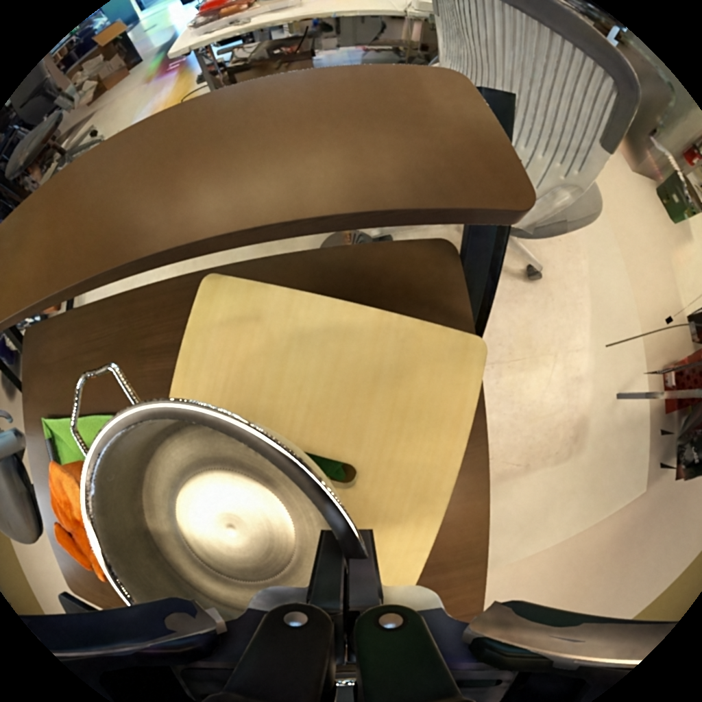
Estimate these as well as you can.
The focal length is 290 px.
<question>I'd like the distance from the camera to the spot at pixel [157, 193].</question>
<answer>0.126 metres from the camera.</answer>
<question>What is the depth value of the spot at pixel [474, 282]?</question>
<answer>It's roughly 0.266 metres from the lens.</answer>
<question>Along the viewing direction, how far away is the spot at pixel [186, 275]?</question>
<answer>0.254 metres.</answer>
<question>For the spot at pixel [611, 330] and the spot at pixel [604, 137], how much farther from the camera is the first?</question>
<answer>0.752 metres more distance.</answer>
